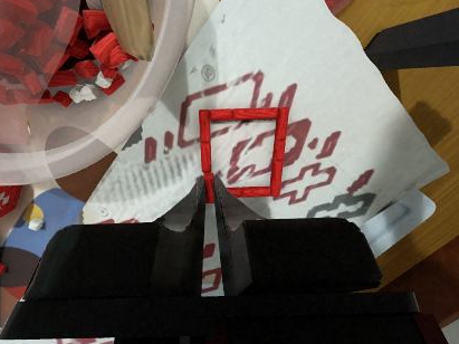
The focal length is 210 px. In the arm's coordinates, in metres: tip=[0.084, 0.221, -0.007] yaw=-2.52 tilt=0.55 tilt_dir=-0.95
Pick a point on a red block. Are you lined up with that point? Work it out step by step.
Red block: pixel (92, 18)
Where the gripper would land: (208, 166)
Offset right in the image ≈ -0.054 m
Offset up in the image ≈ 0.091 m
Image right, in the arm's axes = (cos(yaw), sin(yaw)) = (cos(-2.52), sin(-2.52)) = (-0.813, -0.582)
Image up, in the arm's axes = (-sin(yaw), cos(yaw)) = (0.582, -0.813)
Move = offset right * image right + offset up * image up = -0.054 * (-0.813, -0.582) + 0.091 * (0.582, -0.813) = (0.097, -0.043) m
Goal = tip + move = (0.084, 0.221) + (0.097, -0.043) = (0.181, 0.178) m
Distance to move = sqrt(0.097^2 + (-0.043)^2) = 0.106 m
Lined up (within 0.02 m)? 0.106 >= 0.02, so no
